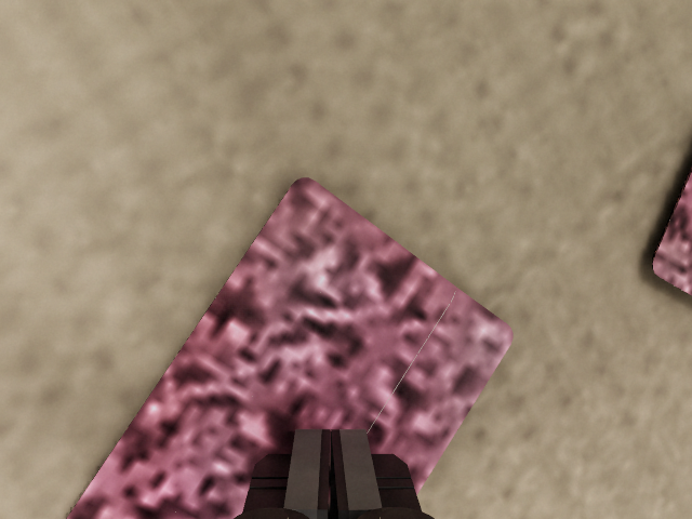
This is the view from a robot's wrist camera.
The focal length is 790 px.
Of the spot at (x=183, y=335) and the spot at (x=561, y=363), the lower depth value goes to the spot at (x=183, y=335).
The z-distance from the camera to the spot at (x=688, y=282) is 18 centimetres.
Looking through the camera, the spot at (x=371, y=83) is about 16 centimetres away.
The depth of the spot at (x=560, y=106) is 17 centimetres.
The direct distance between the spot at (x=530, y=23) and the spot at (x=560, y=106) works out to 2 centimetres.
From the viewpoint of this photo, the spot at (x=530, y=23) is 17 centimetres away.
